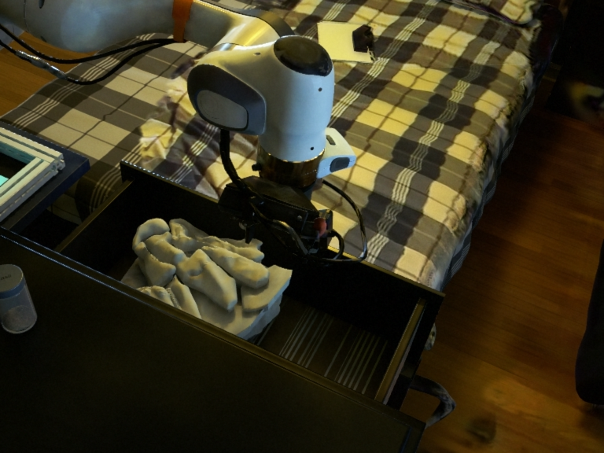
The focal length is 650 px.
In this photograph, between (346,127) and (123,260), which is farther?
(346,127)

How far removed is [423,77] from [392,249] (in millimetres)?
870

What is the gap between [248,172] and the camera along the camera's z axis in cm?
194.5

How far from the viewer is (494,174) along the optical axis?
88.39 inches

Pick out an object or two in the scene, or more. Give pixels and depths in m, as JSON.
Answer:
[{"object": "clear jar", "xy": [15, 320], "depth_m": 0.820}]

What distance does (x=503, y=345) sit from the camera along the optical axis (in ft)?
7.718

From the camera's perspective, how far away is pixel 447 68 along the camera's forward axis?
8.038ft

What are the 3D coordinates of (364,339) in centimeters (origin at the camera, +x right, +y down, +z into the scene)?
(10.7, 19.3, 112.0)

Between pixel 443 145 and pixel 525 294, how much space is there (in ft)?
2.543

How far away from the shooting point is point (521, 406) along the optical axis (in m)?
2.185

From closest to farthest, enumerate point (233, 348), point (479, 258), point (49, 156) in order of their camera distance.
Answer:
point (233, 348) < point (49, 156) < point (479, 258)

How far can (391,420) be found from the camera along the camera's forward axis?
2.644 ft

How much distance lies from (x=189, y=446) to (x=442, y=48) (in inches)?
83.88

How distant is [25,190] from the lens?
141.7 cm

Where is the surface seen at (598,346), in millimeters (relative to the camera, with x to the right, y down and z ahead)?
(933, 377, 2058)

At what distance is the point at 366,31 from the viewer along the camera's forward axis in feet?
8.306

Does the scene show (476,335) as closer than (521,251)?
Yes

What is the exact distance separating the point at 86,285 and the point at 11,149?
29.05 inches
